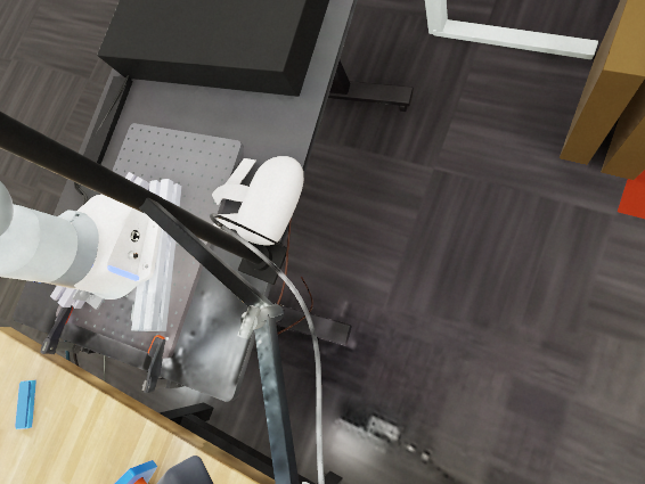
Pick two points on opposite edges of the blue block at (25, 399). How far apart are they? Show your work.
Physical span ~ 9.3 cm
Edges: (23, 427), (27, 380)
Span in pixels = sqrt((27 - 23)**2 + (427 - 380)**2) = 47 px
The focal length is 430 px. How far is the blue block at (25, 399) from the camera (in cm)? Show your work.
Depth = focal length * physical span / span in pixels = 430 * 9.3 / 47 = 85.1 cm
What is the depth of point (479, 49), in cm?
163.7
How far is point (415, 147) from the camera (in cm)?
161.5
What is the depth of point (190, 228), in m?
0.595
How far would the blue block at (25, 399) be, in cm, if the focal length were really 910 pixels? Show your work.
Depth = focal length * physical span / span in pixels = 910 * 9.3 / 47 = 180.1 cm
